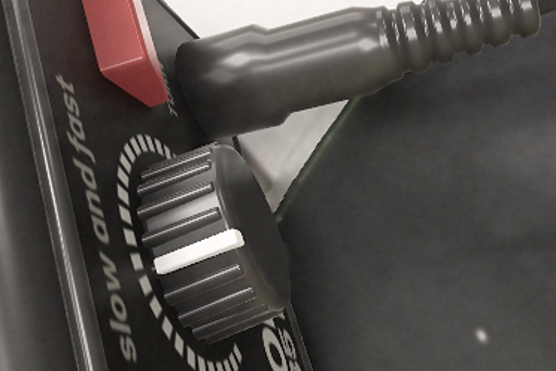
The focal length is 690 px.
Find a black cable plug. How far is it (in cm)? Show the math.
Pixel: (382, 40)
Edge pixels: (184, 96), (536, 0)
Apparent size = √((536 − 184)² + (96 − 0)²) = 365 px
Actual size ≈ 5.3 cm
Depth = focal length × actual size / apparent size = 690 × 5.3 / 365 = 10.0 cm
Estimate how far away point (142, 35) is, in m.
0.080
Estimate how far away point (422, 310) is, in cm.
12.2
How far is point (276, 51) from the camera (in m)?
0.105
